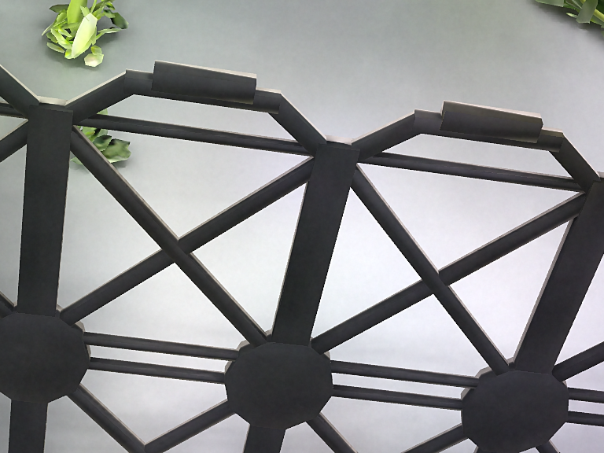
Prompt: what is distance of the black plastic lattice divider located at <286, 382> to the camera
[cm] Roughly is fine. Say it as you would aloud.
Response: twenty-three centimetres

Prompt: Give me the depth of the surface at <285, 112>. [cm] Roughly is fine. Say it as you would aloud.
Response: nineteen centimetres

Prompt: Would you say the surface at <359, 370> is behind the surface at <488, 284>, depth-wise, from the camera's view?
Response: no

